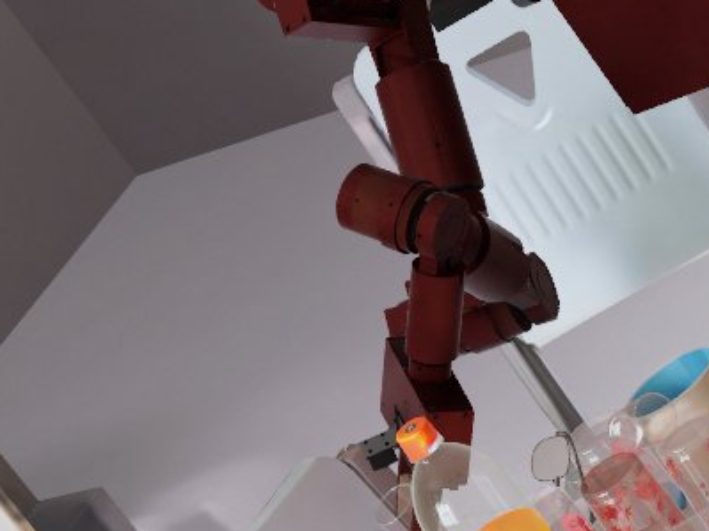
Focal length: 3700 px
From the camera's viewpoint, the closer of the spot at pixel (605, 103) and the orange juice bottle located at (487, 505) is the orange juice bottle located at (487, 505).
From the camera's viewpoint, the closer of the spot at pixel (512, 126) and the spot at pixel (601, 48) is the spot at pixel (601, 48).
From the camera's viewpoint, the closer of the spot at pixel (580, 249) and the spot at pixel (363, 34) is the spot at pixel (363, 34).
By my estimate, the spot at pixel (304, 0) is 3.38 m from the camera.
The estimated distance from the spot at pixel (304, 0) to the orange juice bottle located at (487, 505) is 0.59 m.
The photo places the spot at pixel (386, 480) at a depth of 3.36 m.
